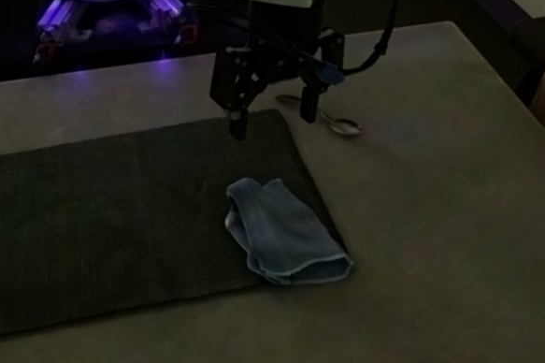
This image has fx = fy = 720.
- What's the physical length of the blue towel at 305,254 in inches?
= 6.1
- Depth of the blue towel at 305,254 from the viewer in inches?
= 30.5
- What gripper opening do I need for the blue towel at 305,254 in inches?
= 3.8
